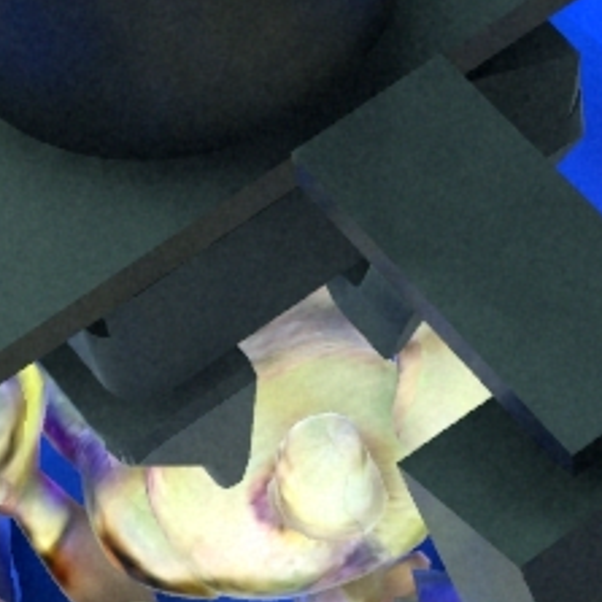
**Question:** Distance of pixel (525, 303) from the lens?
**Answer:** Around 27.0 centimeters

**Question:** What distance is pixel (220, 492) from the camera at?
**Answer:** Around 44.5 centimeters

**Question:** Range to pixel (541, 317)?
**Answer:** Around 26.9 centimeters

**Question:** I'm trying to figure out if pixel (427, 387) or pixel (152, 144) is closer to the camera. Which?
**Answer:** Pixel (152, 144)

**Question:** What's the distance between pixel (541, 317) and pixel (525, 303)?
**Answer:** Around 0.2 centimeters

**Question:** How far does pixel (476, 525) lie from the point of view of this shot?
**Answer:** Around 26.4 centimeters

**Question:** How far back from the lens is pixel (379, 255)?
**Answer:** Around 27.8 centimeters

